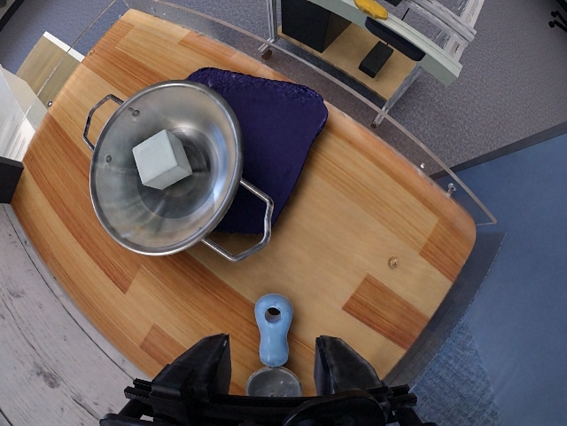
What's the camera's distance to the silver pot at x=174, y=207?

Roughly 149 mm.

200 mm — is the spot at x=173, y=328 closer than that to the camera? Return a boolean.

True

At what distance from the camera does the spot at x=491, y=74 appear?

Roughly 788 mm.

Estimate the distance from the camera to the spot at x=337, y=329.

Roughly 157 mm.

